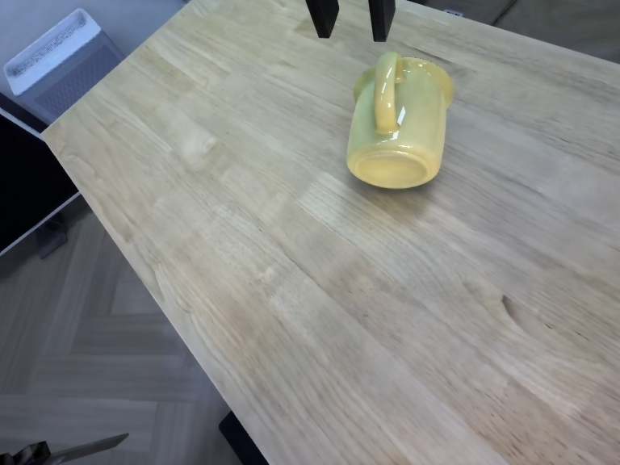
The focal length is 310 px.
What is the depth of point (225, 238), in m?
0.365
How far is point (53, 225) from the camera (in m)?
1.394
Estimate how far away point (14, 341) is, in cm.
128.2
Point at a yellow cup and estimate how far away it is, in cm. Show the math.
Location: (410, 91)
Edges: (354, 113), (445, 129)
Apparent span = √((445 - 354)² + (129 - 113)²) = 92 px
True span ≈ 8.2 cm
Depth = focal length · true span / apparent span = 310 · 8.2 / 92 = 27.6 cm
